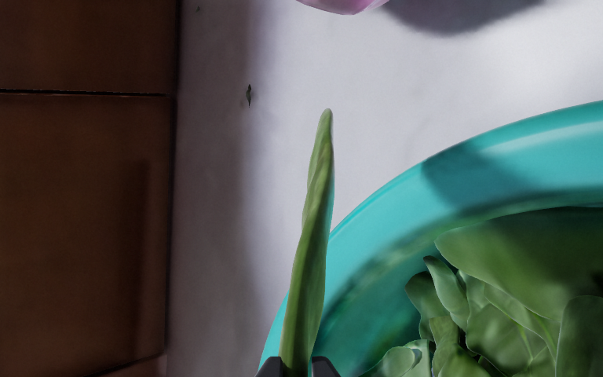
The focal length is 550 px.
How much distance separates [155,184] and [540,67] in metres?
0.46

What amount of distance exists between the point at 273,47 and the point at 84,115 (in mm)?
226

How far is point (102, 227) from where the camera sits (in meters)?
0.62

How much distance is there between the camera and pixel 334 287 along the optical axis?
23.5cm

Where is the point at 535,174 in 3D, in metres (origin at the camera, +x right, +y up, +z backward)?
(0.070, 0.004, -0.164)

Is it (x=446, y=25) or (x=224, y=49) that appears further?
(x=224, y=49)

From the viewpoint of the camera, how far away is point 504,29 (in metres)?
0.34

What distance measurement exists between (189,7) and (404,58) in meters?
0.31

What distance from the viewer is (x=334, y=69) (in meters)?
0.45

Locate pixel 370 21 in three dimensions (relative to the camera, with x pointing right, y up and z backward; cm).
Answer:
(5.3, 12.7, -41.7)

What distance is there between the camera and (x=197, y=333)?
2.159 feet

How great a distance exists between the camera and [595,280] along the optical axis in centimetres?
17.2

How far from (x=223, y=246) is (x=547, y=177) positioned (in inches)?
18.49

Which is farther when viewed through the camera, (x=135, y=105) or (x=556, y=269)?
(x=135, y=105)

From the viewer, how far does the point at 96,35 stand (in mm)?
568

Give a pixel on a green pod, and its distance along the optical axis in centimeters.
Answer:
(449,336), 24.0 centimeters

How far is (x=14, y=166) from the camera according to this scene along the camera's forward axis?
0.55 metres

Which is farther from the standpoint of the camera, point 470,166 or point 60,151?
point 60,151
